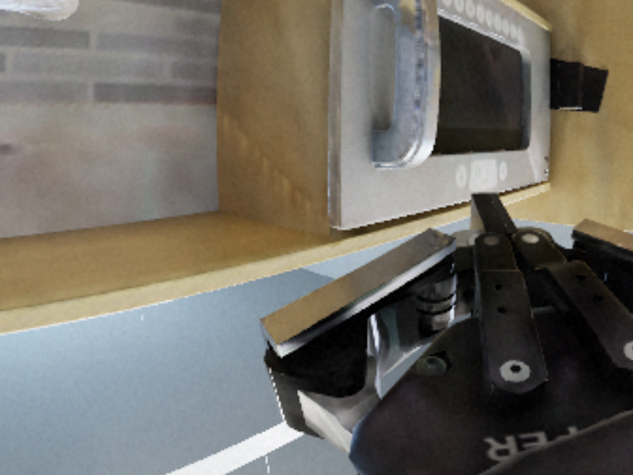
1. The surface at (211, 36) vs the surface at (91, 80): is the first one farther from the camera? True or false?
true
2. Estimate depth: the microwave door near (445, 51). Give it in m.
about 0.270 meters
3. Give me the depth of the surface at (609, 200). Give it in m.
about 0.373 meters
